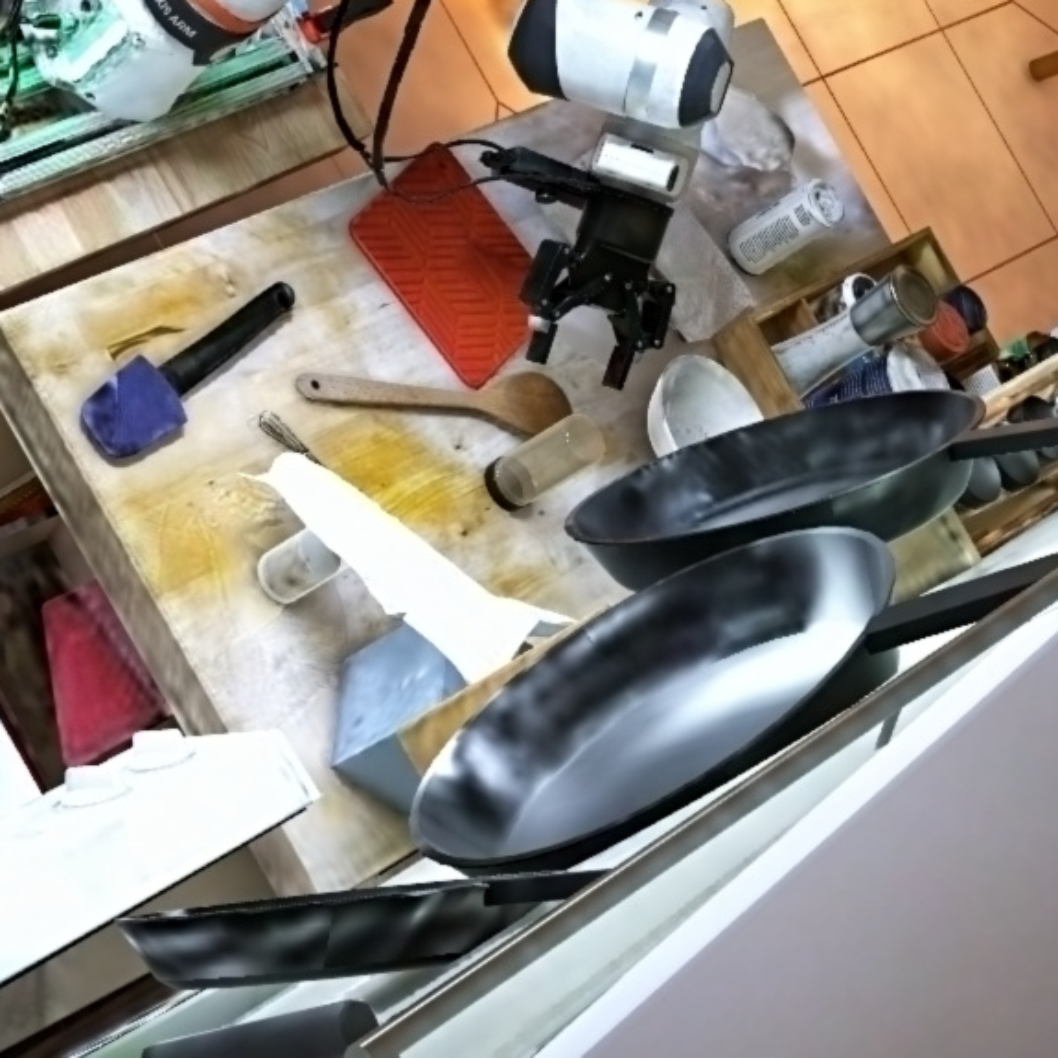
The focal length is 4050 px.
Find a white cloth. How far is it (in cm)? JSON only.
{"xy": [333, 512], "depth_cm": 321.2}
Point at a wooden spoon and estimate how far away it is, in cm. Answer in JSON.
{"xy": [506, 398], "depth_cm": 357.5}
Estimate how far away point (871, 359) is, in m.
3.87
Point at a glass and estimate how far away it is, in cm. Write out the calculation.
Position in the image: (552, 446)
Edges: (500, 489), (599, 429)
Size in pixels = sqrt((599 - 500)^2 + (489 - 429)^2) = 116 px
True size ≈ 10.3 cm
Depth = focal length * true size / size in pixels = 4050 * 10.3 / 116 = 359.6 cm
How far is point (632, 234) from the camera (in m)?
3.47
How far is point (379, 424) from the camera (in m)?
3.46
